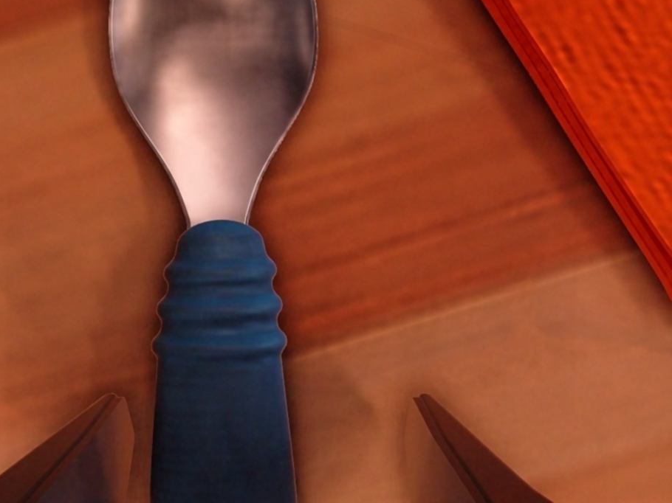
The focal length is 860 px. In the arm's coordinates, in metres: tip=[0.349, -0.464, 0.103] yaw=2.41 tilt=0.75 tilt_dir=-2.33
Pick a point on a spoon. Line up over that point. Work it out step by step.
Spoon: at (224, 102)
Going straight down, the gripper lands at: (269, 397)
Gap right in the image ~ -0.007 m
Gap up in the image ~ 0.046 m
Image right, in the arm's axes = (cos(yaw), sin(yaw)) = (cos(2.41), sin(2.41)) = (-0.744, 0.668)
Image up, in the arm's axes = (-sin(yaw), cos(yaw)) = (-0.668, -0.744)
Move = gap right * image right + gap up * image up = -0.007 * (-0.744, 0.668) + 0.046 * (-0.668, -0.744) = (-0.026, -0.039) m
New position = tip + move = (0.349, -0.464) + (-0.026, -0.039) = (0.323, -0.503) m
Distance to move = sqrt((-0.026)**2 + (-0.039)**2) = 0.047 m
Lined up before moving (within 0.02 m)? 0.047 >= 0.02, so no
